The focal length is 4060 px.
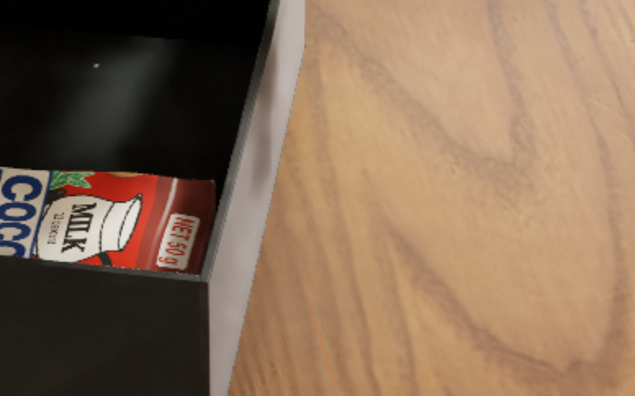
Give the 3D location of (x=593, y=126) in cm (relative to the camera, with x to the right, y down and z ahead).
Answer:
(9.1, -2.4, 134.0)

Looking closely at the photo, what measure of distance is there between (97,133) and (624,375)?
0.198 m

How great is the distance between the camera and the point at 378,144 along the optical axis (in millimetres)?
1333

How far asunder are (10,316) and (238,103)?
0.573 ft

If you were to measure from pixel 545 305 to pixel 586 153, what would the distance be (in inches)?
2.87

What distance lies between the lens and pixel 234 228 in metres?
1.214

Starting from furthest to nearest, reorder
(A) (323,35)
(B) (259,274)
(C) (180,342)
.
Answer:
(A) (323,35) → (B) (259,274) → (C) (180,342)

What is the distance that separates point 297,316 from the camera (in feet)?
4.182

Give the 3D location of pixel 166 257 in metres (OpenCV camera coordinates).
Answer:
(-0.046, 0.018, 1.226)

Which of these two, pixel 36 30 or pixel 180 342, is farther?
pixel 36 30

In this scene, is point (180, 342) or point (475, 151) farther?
point (475, 151)

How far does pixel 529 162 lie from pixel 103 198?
159 millimetres

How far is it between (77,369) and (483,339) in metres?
0.139

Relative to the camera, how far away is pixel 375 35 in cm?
137.3

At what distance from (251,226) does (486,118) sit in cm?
12.0

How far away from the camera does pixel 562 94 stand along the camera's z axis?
53.22 inches

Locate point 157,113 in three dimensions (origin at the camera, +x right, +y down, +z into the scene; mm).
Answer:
(-53, -28, 1337)

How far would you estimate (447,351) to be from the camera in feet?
4.146

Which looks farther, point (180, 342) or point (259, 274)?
point (259, 274)

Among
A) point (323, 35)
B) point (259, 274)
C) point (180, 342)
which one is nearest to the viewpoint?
point (180, 342)

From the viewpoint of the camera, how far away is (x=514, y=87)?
1.354 m

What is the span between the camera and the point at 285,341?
49.87 inches

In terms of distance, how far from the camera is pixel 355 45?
1370mm
